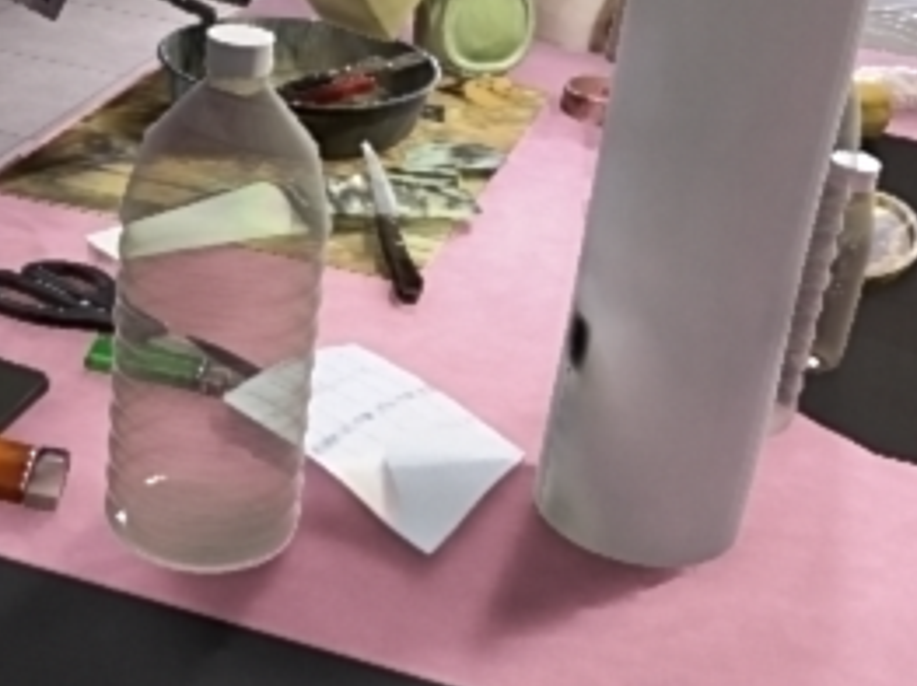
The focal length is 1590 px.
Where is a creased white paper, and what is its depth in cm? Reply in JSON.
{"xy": [362, 400], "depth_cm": 82.1}
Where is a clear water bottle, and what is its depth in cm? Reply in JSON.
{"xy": [187, 411], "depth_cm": 66.0}
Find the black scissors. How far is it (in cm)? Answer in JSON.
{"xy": [36, 285], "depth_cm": 91.7}
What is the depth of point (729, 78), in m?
0.64
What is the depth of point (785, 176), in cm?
66.3
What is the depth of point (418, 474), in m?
0.77
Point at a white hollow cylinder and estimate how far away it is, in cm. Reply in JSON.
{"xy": [747, 92], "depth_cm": 64.5}
